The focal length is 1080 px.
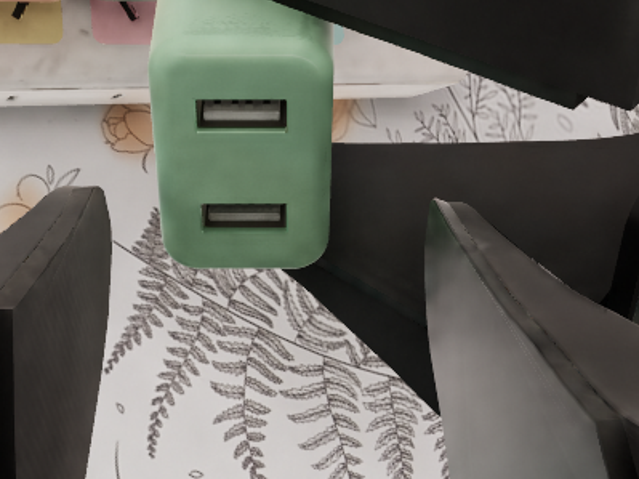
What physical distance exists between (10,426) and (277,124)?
0.218 ft

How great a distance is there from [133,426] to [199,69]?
190 millimetres

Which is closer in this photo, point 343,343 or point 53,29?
point 53,29

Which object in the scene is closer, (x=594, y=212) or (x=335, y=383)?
(x=594, y=212)

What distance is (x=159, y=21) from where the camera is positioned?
151 millimetres

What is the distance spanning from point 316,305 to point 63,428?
224mm

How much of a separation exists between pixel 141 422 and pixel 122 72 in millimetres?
102

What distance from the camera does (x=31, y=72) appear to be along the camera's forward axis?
0.896 ft

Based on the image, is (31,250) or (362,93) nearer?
(31,250)

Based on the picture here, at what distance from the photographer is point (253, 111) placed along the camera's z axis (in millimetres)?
151

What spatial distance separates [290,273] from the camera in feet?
0.597

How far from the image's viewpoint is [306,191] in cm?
15.8

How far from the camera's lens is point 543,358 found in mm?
92

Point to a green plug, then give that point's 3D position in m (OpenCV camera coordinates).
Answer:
[221,164], at (-0.014, -0.011, 0.155)

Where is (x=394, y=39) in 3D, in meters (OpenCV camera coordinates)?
(0.010, -0.026, 0.141)

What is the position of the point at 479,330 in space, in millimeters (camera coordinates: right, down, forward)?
(17, 10, 116)

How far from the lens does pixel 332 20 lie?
0.146 m

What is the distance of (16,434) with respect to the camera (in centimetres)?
10.1
